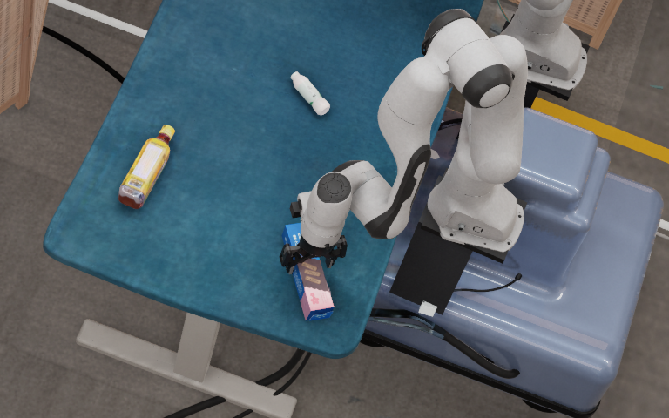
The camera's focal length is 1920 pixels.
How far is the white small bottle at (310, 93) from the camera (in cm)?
452.0
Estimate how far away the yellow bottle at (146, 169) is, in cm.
430.3
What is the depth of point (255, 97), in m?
4.472
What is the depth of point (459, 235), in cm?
435.3
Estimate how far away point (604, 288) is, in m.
4.791
